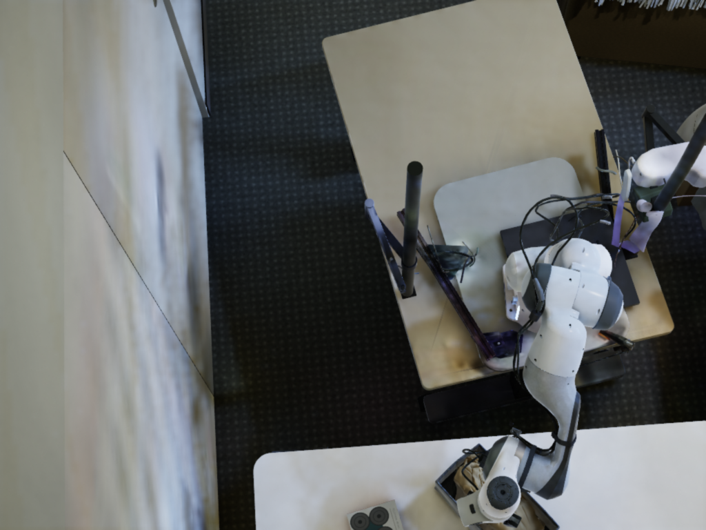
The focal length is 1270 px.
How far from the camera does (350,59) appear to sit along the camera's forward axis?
12.022 feet

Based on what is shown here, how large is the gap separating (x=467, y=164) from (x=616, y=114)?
1.073 metres

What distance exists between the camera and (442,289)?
3439 millimetres

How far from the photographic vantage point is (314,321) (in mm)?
4211

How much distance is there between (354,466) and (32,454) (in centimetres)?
152.5

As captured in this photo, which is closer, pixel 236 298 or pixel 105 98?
pixel 105 98

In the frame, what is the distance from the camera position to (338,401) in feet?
13.525

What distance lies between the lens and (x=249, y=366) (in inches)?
164.20

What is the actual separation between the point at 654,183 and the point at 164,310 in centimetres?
127.3

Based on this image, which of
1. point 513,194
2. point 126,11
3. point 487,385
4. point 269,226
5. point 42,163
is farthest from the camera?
point 269,226

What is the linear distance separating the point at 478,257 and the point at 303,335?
93.6cm

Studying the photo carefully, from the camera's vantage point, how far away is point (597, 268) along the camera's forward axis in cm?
276.8

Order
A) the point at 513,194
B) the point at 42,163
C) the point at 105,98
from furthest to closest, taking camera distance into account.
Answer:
1. the point at 513,194
2. the point at 105,98
3. the point at 42,163

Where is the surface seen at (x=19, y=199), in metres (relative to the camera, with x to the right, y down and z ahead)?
(-0.490, -0.097, 1.869)

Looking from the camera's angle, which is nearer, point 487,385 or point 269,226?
point 487,385

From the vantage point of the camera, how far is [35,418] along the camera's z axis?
1.855 meters

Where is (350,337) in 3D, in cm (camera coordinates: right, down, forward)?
(-0.8, 24.0, 418.9)

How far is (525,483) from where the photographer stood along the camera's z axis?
2.780 m

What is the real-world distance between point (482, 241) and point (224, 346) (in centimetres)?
111.7

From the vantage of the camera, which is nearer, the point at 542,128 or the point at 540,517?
the point at 540,517

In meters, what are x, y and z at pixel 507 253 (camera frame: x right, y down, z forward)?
(0.417, -0.031, 3.424)

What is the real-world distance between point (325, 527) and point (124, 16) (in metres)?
1.353

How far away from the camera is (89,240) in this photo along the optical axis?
242.1 cm
